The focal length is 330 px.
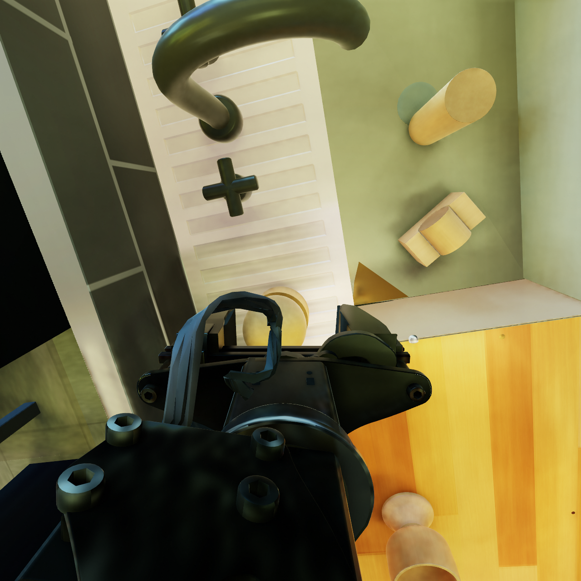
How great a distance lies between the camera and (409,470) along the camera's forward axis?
26.9cm

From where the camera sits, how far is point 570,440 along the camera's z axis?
0.248 meters

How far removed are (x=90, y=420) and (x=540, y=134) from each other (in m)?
1.164

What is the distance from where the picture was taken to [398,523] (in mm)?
265

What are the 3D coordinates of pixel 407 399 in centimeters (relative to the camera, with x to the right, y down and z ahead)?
(4.1, 3.8, 11.5)

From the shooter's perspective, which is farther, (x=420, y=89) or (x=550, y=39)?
(x=420, y=89)

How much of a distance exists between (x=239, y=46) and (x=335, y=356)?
0.109 m

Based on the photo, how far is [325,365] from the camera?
0.369ft

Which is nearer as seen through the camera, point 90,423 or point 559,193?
point 559,193

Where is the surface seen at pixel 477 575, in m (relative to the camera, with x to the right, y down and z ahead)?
(0.164, 0.250, 0.291)

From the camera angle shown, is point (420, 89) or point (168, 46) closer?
point (168, 46)

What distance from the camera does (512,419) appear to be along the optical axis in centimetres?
24.8

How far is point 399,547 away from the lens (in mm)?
235

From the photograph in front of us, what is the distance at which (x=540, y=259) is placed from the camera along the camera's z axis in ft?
0.911

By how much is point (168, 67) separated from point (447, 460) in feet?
1.013

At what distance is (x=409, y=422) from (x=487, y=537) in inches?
5.10

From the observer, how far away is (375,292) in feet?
1.069

